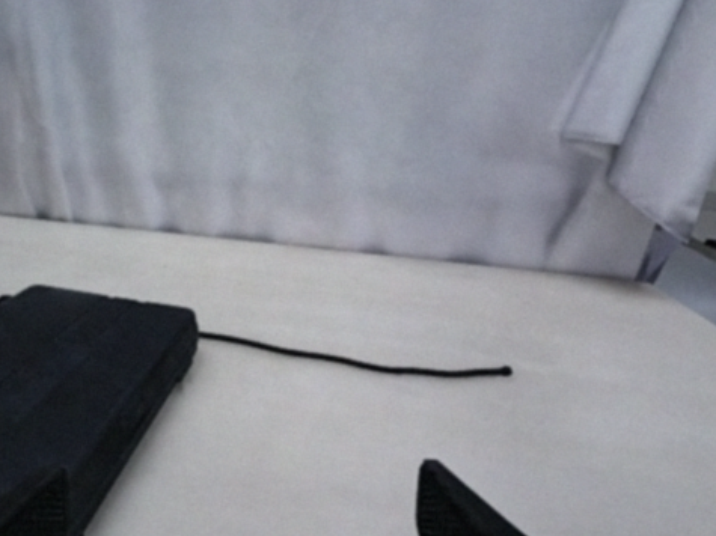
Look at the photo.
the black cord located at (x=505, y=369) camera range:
45.9 centimeters
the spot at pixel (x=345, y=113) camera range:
60.0 centimeters
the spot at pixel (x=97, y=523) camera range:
22.7 centimeters
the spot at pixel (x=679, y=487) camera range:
37.7 centimeters
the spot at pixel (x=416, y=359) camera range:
45.9 centimeters
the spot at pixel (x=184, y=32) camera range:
52.1 centimeters
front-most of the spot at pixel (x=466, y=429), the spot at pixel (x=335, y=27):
the spot at pixel (x=466, y=429)
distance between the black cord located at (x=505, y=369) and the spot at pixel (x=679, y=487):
14.3 centimeters
